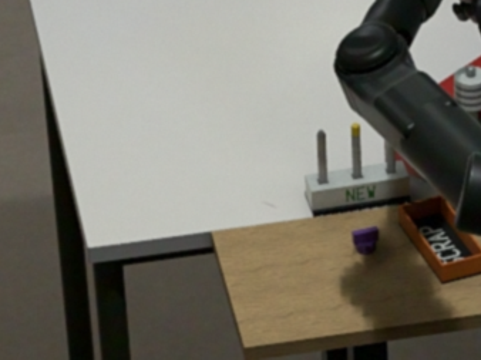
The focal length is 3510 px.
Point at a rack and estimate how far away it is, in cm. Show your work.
Location: (337, 195)
Endpoints: (306, 196), (409, 180)
Apparent size = √((409 - 306)² + (196 - 180)²) = 104 px
True size ≈ 13.8 cm
Depth = focal length · true size / apparent size = 3510 · 13.8 / 104 = 465.8 cm
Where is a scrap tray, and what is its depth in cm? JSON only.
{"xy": [457, 253], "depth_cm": 452.4}
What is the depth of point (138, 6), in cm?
506.0
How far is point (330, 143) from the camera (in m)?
4.754
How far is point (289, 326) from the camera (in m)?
4.405
